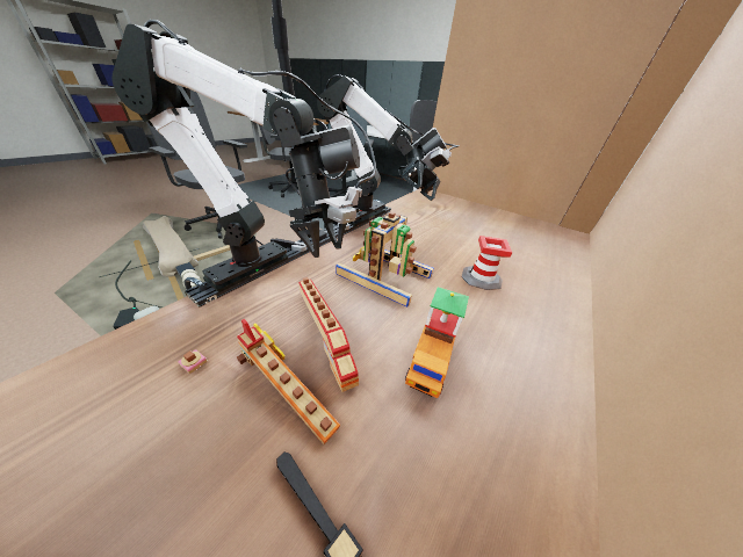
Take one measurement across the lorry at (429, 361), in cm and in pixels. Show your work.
Physical size ≈ 5.9 cm
Edges: (413, 356), (448, 368)
Apparent size = √((448 − 413)² + (368 − 356)²) = 37 px
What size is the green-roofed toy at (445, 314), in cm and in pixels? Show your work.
Physical size ≈ 8.2 cm
Edges: (440, 331), (453, 291)
Apparent size = √((453 − 440)² + (331 − 291)²) = 42 px
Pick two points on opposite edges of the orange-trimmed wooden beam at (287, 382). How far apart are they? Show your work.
Physical size ≈ 18.5 cm
Edges: (257, 347), (332, 435)
Apparent size = √((332 − 257)² + (435 − 347)²) = 116 px
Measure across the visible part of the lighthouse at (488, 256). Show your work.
Physical size ≈ 14.2 cm
Edges: (479, 287), (494, 237)
Apparent size = √((494 − 479)² + (287 − 237)²) = 52 px
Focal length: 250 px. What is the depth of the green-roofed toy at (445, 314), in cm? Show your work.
Depth = focal length × physical size / apparent size = 250 × 8.2 / 42 = 48.8 cm
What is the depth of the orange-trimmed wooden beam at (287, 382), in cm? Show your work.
Depth = focal length × physical size / apparent size = 250 × 18.5 / 116 = 39.9 cm
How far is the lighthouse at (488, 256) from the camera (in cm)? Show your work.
Depth = focal length × physical size / apparent size = 250 × 14.2 / 52 = 68.3 cm
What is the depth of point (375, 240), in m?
0.569
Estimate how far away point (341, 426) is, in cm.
38.7
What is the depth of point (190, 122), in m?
0.472
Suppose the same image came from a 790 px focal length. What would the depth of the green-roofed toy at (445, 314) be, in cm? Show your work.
Depth = focal length × physical size / apparent size = 790 × 8.2 / 42 = 154.2 cm
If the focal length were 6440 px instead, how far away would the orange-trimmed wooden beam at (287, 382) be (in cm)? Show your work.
Depth = focal length × physical size / apparent size = 6440 × 18.5 / 116 = 1027.1 cm
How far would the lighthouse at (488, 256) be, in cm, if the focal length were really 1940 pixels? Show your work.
Depth = focal length × physical size / apparent size = 1940 × 14.2 / 52 = 529.8 cm
